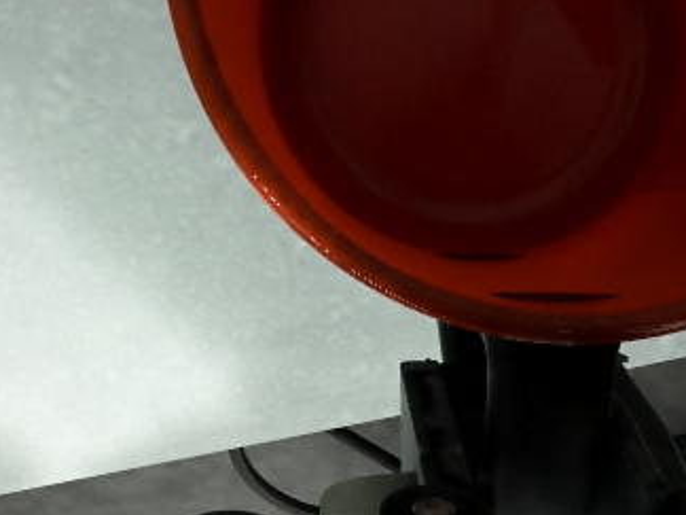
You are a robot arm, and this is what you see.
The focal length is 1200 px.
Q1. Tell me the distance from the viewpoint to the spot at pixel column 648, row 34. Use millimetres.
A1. 205 millimetres

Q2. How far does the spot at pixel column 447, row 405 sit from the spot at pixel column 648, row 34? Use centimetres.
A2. 8.8 centimetres

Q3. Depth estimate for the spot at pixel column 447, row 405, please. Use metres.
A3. 0.150 metres

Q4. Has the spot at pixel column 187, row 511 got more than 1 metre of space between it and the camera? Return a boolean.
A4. true

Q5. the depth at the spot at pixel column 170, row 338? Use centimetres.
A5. 32.2 centimetres

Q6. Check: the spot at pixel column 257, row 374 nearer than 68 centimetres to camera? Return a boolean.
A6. true

